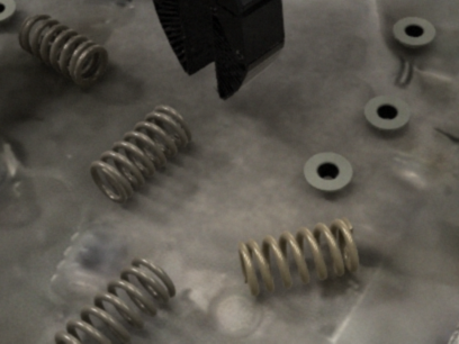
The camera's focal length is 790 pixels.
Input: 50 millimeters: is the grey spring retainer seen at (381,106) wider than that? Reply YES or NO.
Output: NO
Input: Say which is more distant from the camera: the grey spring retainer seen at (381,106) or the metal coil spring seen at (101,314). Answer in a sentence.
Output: The grey spring retainer lies farther out.
